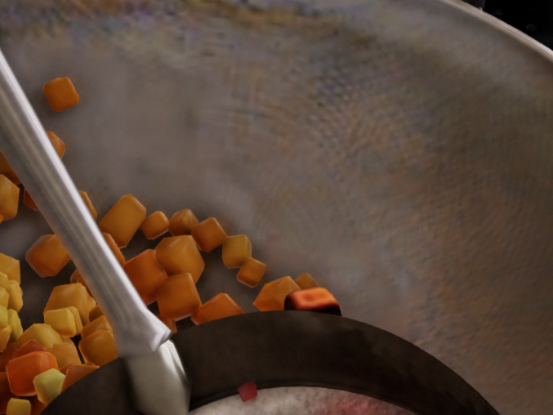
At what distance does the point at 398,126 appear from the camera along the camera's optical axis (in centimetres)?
40.4

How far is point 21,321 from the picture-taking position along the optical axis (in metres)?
0.399

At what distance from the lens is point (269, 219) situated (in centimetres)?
41.1

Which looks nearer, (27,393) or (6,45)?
(27,393)

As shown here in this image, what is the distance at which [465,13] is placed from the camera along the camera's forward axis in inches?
15.53

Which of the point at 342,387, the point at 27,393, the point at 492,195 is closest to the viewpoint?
the point at 342,387

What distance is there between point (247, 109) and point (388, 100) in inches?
1.59

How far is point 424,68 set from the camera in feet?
1.317

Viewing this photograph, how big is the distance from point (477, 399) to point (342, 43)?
131mm

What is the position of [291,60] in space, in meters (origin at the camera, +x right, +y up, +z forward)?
(0.004, 0.041, 0.414)

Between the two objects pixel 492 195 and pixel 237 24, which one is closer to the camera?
pixel 492 195

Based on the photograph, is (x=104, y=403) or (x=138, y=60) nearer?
(x=104, y=403)

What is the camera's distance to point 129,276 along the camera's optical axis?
401 millimetres

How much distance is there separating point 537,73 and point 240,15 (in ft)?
0.283

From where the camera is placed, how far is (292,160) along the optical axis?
0.413 meters

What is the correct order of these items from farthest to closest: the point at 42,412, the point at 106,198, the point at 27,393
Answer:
the point at 106,198 > the point at 27,393 > the point at 42,412

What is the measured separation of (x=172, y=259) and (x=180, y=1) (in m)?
0.074

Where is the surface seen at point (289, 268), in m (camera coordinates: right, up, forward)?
(0.004, -0.017, 0.406)

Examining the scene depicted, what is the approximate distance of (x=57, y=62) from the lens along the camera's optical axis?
414 mm

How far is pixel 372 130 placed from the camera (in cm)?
40.7

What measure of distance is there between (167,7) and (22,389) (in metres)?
0.120

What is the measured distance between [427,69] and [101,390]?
133mm

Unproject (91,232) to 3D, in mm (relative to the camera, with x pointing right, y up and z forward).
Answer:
(-43, -6, 346)
